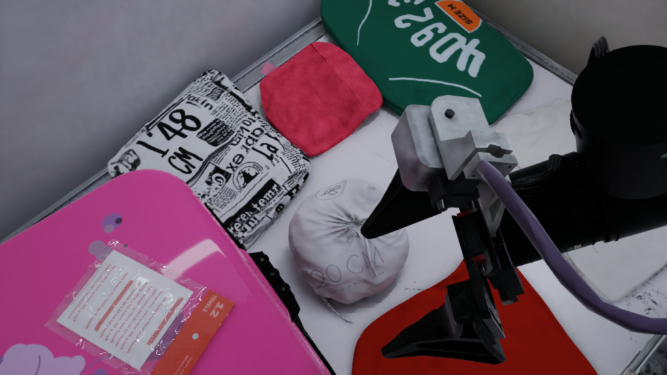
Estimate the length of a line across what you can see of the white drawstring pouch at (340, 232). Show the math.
True size ≈ 15.6 cm
Edge pixels: (306, 198), (390, 282)
Size in the image = sqrt((390 - 306)^2 + (282 - 198)^2) = 119 px
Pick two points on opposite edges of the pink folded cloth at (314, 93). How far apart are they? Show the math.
True size ≈ 17.6 cm
Edge pixels: (274, 128), (353, 59)
Size in the image = sqrt((353 - 274)^2 + (128 - 59)^2) = 105 px
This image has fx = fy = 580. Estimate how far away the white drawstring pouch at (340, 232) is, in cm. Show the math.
Depth = focal length * true size / size in the image = 580 * 15.6 / 119 = 76.0 cm
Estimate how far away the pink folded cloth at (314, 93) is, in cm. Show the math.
Depth = focal length * true size / size in the image = 580 * 17.6 / 105 = 97.2 cm
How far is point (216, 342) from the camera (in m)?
0.534
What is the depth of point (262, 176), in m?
0.865
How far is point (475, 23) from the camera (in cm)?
101.0
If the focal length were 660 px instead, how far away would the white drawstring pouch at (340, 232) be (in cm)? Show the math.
Depth = focal length * true size / size in the image = 660 * 15.6 / 119 = 86.5 cm
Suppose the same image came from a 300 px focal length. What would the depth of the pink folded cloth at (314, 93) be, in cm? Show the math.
Depth = focal length * true size / size in the image = 300 * 17.6 / 105 = 50.3 cm
